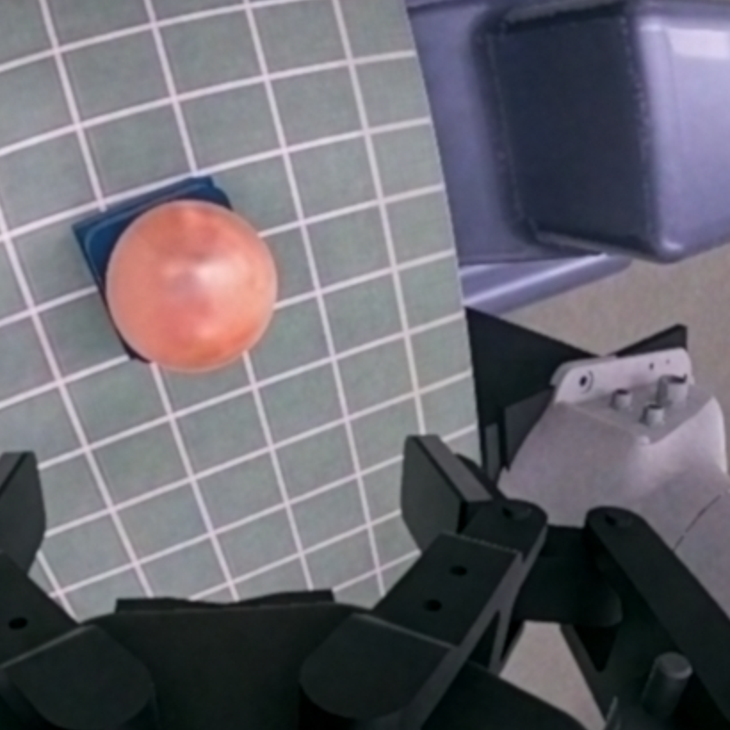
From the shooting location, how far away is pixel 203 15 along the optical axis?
0.278 m

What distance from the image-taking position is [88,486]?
314 mm

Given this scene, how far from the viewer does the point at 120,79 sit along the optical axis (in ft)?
0.883

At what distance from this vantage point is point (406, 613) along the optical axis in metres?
0.073

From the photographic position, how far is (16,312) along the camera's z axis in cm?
27.5

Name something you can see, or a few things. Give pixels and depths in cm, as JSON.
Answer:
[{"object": "ball", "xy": [177, 294], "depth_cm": 19.7}]

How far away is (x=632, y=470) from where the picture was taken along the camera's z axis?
0.378m

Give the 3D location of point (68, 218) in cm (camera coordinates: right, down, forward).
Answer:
(-13.6, -7.2, 27.6)

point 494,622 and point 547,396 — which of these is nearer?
point 494,622

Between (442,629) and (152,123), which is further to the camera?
(152,123)

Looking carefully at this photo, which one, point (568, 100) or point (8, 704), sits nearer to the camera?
point (8, 704)

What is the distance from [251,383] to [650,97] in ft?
1.095

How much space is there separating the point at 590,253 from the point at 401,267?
0.285 meters

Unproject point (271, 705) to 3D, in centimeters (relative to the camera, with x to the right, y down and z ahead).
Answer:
(-0.9, 3.7, 6.4)

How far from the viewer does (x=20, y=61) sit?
0.803ft

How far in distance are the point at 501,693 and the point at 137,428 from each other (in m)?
0.286

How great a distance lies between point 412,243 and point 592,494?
0.191 m

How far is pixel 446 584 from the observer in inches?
3.11
